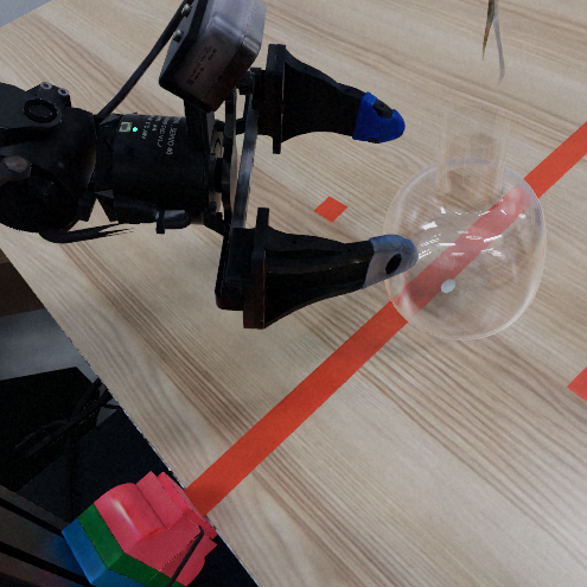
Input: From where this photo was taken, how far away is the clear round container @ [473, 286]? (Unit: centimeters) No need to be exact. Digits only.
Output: 30
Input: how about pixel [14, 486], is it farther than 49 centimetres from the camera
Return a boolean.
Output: True
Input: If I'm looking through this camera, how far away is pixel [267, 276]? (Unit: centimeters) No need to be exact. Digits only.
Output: 27
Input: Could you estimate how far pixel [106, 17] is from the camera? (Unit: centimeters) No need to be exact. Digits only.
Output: 69
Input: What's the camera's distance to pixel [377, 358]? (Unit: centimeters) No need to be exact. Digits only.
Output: 36
